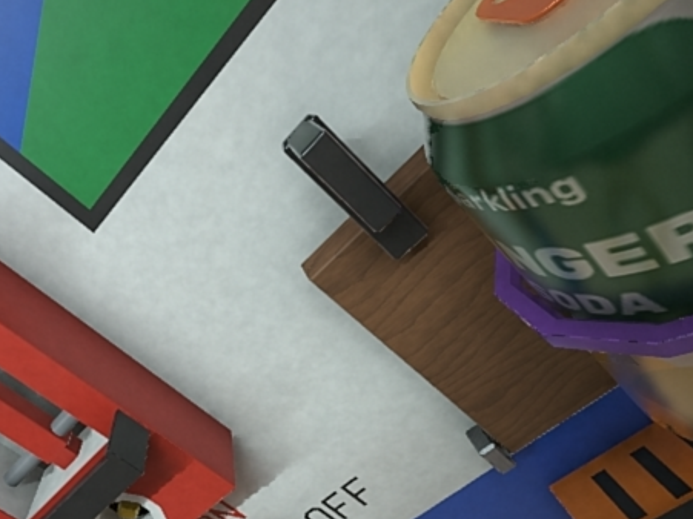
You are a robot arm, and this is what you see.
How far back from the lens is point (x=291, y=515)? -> Maybe 0.236 m.
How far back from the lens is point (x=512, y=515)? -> Maybe 0.261 m.
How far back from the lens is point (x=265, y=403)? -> Maybe 0.213 m.
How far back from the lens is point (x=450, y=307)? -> Maybe 0.194 m.
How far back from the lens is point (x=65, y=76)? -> Maybe 0.159 m.
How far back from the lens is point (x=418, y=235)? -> Maybe 0.170 m.
